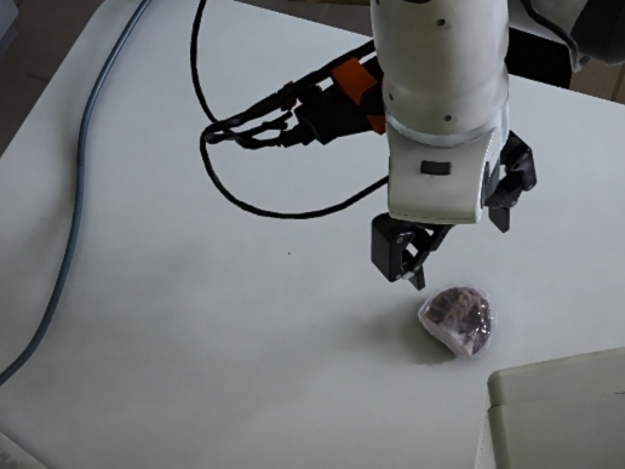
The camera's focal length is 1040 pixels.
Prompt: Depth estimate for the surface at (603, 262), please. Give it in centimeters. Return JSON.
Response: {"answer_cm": 101.9}

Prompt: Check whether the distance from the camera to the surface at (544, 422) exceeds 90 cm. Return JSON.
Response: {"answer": false}

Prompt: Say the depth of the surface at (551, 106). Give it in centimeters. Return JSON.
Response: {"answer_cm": 111.2}

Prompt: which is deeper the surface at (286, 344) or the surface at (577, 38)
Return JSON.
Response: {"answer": "surface at (286, 344)"}

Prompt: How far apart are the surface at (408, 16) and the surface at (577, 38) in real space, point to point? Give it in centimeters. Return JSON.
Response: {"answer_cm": 12.4}

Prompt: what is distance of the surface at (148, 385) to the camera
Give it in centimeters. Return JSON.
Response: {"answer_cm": 100.2}

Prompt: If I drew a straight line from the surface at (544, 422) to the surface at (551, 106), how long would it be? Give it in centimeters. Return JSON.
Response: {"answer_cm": 55.2}

